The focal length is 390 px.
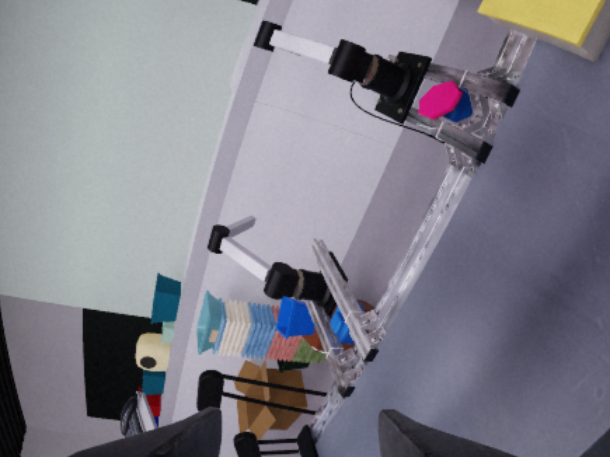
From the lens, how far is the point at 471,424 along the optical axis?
0.440 meters

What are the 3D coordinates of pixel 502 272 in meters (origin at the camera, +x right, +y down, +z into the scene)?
(0.258, 0.051, 0.466)

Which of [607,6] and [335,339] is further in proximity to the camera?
[335,339]

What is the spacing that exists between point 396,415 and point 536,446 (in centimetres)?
35.2

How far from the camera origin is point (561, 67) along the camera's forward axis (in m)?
0.422

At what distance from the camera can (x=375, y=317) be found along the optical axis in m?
0.729

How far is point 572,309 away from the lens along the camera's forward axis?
35.6 cm

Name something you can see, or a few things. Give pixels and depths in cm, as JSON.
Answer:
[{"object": "bright pink slab", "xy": [434, 101], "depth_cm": 62.7}, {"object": "yellow case", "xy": [544, 11], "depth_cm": 40.1}]

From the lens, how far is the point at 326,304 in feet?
3.030

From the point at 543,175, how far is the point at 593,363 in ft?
0.780

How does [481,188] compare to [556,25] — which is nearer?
[556,25]

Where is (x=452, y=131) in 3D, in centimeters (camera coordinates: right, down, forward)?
(23.4, -16.2, 59.1)

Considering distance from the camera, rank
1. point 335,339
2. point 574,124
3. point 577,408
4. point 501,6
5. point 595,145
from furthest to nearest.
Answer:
point 335,339
point 501,6
point 574,124
point 595,145
point 577,408

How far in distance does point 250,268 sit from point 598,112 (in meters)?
0.774

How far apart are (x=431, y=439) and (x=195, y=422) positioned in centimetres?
7.9

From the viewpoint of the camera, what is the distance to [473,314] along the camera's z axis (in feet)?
1.627

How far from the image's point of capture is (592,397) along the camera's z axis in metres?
0.301

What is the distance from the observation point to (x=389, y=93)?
729 mm
